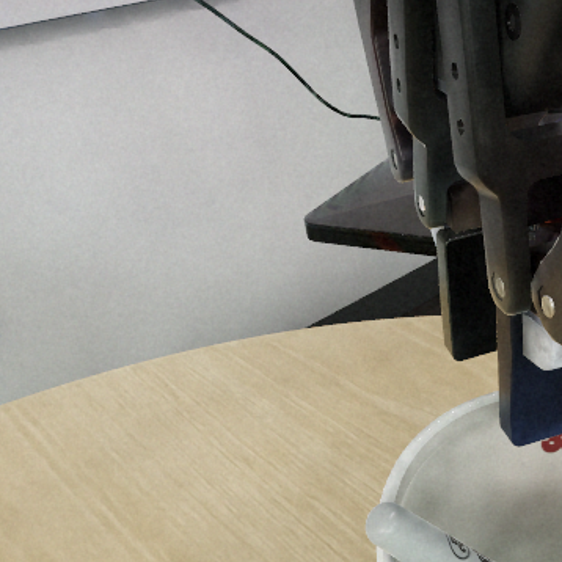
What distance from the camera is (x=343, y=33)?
1502 millimetres

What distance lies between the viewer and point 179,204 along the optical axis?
140.4 cm

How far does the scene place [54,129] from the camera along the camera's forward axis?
1243 millimetres

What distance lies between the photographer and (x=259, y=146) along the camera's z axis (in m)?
1.47

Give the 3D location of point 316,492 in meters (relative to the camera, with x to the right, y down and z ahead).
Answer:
(0.016, 0.094, 0.289)

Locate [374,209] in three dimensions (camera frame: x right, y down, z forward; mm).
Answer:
(78, -57, 541)

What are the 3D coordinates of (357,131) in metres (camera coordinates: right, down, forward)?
(0.187, -0.351, 1.594)

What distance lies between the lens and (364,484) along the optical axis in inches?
11.27

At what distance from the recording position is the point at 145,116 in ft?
4.33

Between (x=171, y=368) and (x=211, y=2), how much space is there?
108.8cm

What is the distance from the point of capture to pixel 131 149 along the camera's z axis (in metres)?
1.32

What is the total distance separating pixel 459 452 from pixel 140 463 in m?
0.21

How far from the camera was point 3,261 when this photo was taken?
4.122 ft

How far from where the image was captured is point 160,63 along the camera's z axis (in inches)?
51.57
